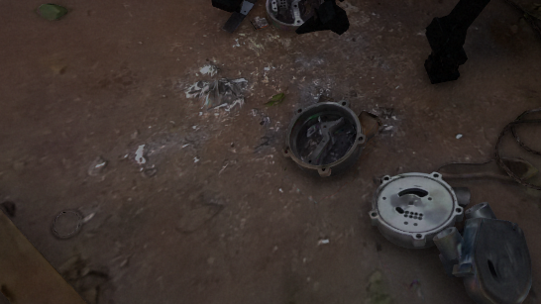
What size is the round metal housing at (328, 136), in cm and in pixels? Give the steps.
Physical span ~ 18.4 cm
Opposite edges: (309, 174), (347, 100)
Span in pixels = sqrt((347 - 309)**2 + (174 - 100)**2) = 83 px
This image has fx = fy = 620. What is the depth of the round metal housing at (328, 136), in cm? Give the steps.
Distance = focal length * physical span / span in pixels = 620 * 18.4 / 83 = 137.4 cm
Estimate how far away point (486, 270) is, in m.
1.12
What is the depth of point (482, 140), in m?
1.38
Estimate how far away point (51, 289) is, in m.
1.18
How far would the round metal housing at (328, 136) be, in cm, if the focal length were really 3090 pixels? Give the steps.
Distance = focal length * physical span / span in pixels = 3090 * 18.4 / 83 = 685.0 cm
